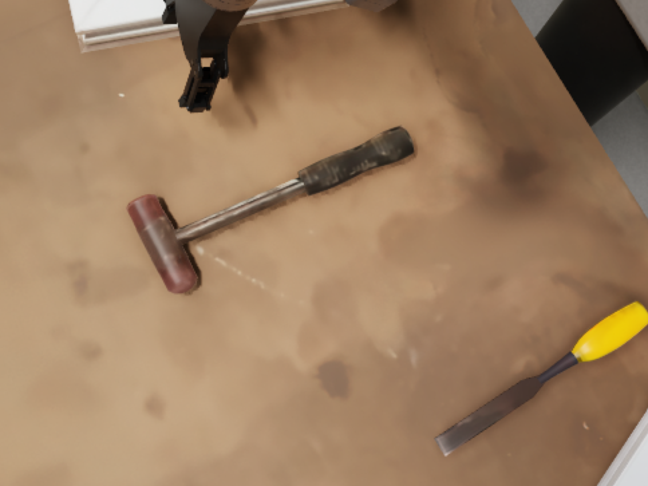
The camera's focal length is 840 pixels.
which is deeper the mallet at (x=169, y=269) or the surface at (x=643, y=200)
Answer: Of the mallet at (x=169, y=269) and the surface at (x=643, y=200), the one sitting further away is the surface at (x=643, y=200).
What's the distance to the yellow handled chisel at (x=631, y=316) from the camera position?
Answer: From the look of it, the yellow handled chisel at (x=631, y=316) is 31.0 inches from the camera.
Please tell me the depth of the surface at (x=612, y=320) as seen from the camera.
Answer: The surface at (x=612, y=320) sits 31.0 inches from the camera.
How much distance separates the camera from the surface at (x=139, y=7)?
Answer: The photo places the surface at (x=139, y=7) at a depth of 31.4 inches.
Distance from camera: which is greater, the surface at (x=624, y=479) or the surface at (x=636, y=131)?
Answer: Comparing the surface at (x=624, y=479) with the surface at (x=636, y=131), the object at greater depth is the surface at (x=636, y=131).
Give the depth of the surface at (x=613, y=122) relative to the camera.
Answer: The surface at (x=613, y=122) sits 55.2 inches from the camera.
what depth is the surface at (x=375, y=142) at
Answer: The surface at (x=375, y=142) sits 31.5 inches from the camera.
